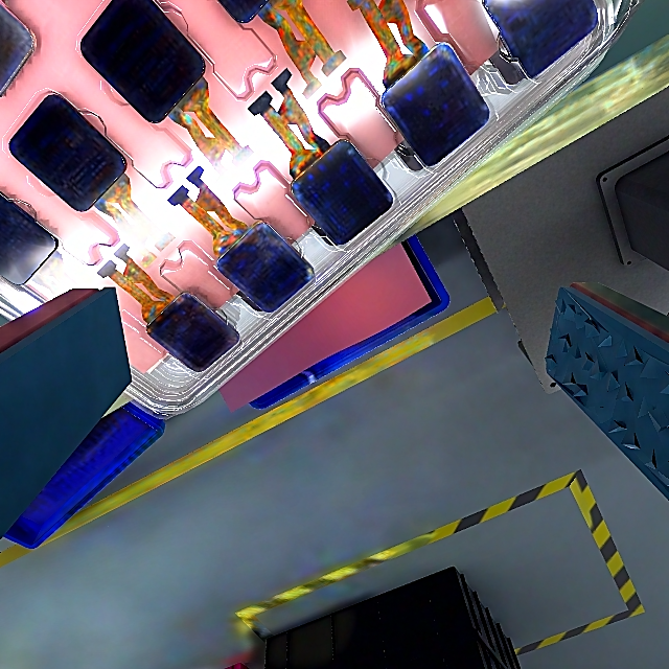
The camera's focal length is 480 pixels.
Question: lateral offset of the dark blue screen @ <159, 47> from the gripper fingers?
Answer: Relative to the jaws, the side-to-side position of the dark blue screen @ <159, 47> is 6.6 cm left.

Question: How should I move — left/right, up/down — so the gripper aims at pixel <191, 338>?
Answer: Getting the TCP in line with pixel <191, 338> takes 7.2 cm left and 5.8 cm down.

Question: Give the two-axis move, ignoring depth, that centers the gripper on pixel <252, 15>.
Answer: Getting the TCP in line with pixel <252, 15> takes 3.0 cm left and 8.0 cm up.

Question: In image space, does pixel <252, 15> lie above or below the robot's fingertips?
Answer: In the frame, pixel <252, 15> is above the robot's fingertips.

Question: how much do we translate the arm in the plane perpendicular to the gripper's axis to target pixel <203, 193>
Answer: For the TCP to aim directly at pixel <203, 193>, the required in-plane correction is 5.6 cm left and 1.5 cm up.

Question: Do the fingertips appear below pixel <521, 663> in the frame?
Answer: No.

